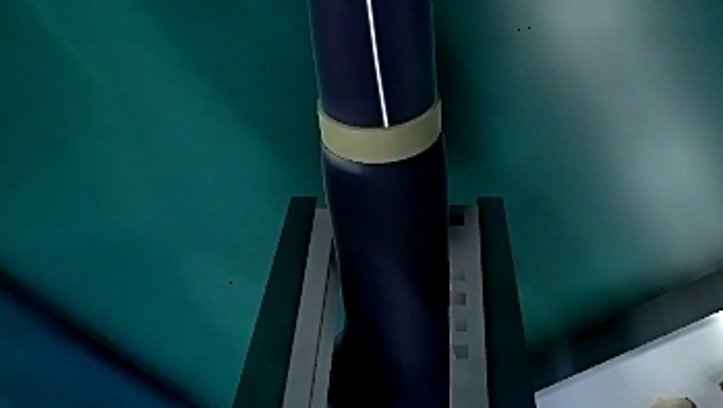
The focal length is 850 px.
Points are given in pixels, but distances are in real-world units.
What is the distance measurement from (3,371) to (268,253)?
4.6 cm

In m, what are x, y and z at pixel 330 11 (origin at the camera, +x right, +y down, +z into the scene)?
(-0.003, -0.020, 0.087)

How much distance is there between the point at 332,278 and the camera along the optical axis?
0.369 ft

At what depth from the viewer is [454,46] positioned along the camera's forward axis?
0.382 ft

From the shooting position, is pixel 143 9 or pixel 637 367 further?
pixel 637 367

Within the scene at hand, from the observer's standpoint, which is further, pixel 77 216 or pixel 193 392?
pixel 193 392

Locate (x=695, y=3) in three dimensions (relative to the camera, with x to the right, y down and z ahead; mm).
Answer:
(45, -27, 109)

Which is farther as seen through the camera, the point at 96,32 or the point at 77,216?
the point at 77,216

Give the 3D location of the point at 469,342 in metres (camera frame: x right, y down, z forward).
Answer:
(0.013, 0.016, 0.098)

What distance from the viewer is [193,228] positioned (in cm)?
14.3

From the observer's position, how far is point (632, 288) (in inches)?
5.79

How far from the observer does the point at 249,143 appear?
5.13 inches

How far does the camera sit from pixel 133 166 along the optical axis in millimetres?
135

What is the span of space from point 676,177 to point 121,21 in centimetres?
8.5

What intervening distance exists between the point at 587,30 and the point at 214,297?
81 mm

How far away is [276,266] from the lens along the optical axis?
0.360 feet

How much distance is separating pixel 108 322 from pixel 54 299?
0.033 feet

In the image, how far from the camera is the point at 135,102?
0.127 m

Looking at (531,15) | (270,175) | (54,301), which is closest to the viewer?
(531,15)

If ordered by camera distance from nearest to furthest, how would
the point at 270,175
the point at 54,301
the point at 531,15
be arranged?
1. the point at 531,15
2. the point at 270,175
3. the point at 54,301

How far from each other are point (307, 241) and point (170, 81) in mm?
32

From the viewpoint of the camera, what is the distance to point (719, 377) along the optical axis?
148mm

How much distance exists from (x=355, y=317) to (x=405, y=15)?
0.146 ft
